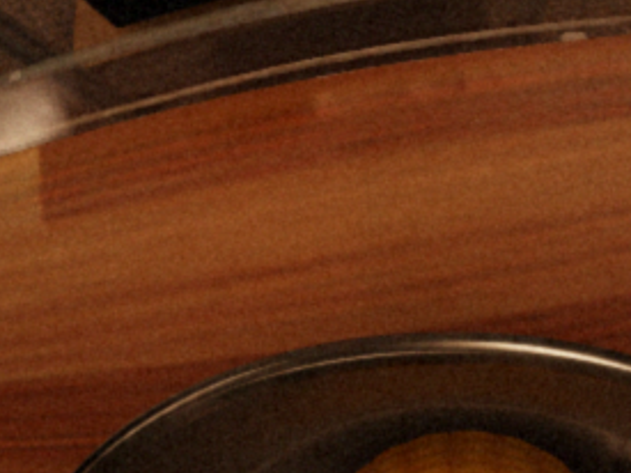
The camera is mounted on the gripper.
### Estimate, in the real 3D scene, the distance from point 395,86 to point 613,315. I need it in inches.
I'd say 2.1 inches.

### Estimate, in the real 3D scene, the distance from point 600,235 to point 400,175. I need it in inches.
I'd say 1.4 inches.

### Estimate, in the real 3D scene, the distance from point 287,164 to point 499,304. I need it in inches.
I'd say 1.7 inches.

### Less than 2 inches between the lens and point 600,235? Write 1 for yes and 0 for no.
0

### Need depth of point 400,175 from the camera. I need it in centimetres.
The depth is 10.1 centimetres.

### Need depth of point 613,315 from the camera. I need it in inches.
3.6 inches from the camera.

